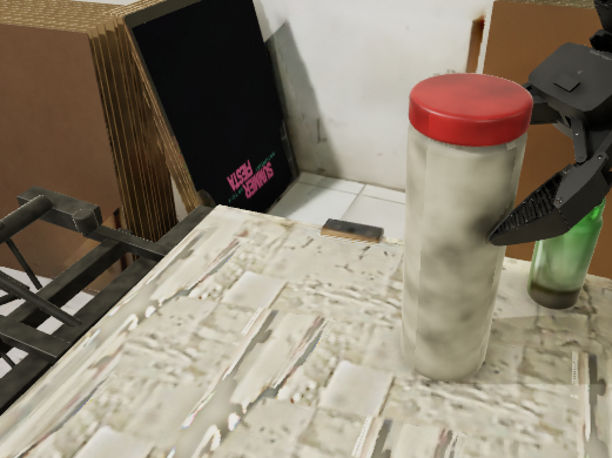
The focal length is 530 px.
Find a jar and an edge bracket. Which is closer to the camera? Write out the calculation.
Jar: at (449, 130), depth ≈ 35.0 cm
Edge bracket: at (342, 229), depth ≈ 68.8 cm
Depths: 35.0 < 68.8
Answer: jar
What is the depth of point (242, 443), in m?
0.45
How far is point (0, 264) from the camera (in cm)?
179.6
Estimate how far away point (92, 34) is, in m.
1.30
